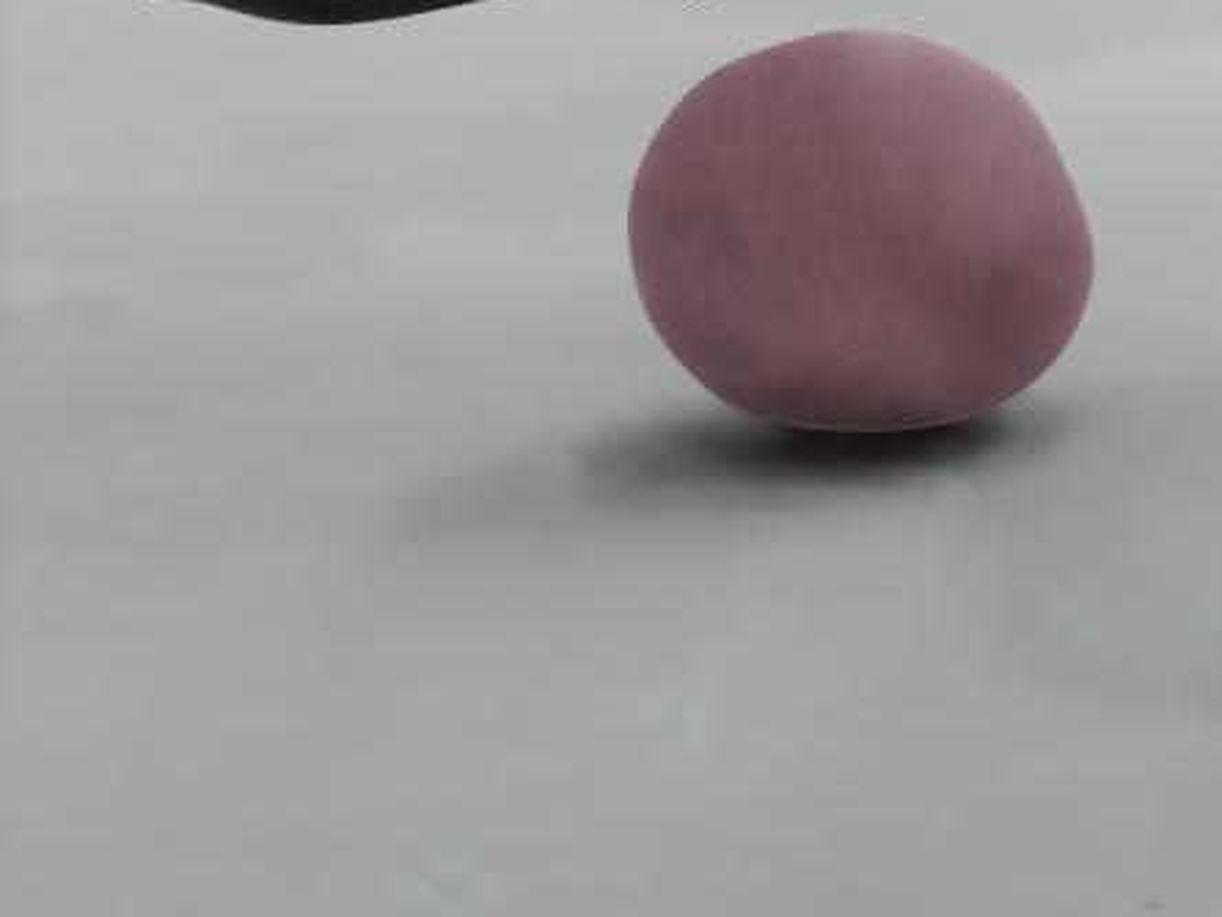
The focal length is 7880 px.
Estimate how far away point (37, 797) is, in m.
1.016
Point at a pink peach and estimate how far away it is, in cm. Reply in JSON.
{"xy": [879, 177], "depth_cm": 113.5}
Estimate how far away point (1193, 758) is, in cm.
99.1
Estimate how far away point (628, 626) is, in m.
1.075
